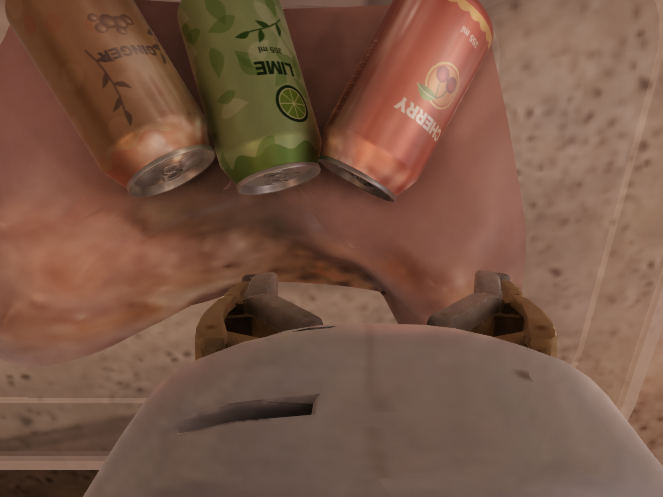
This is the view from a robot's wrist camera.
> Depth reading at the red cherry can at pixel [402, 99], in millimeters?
The red cherry can at pixel [402, 99] lies at roughly 242 mm from the camera.
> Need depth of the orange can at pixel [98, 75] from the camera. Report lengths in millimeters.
From the viewpoint of this photo, the orange can at pixel [98, 75] is 242 mm away.
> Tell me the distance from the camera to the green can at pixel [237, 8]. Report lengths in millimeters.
The depth of the green can at pixel [237, 8] is 262 mm.
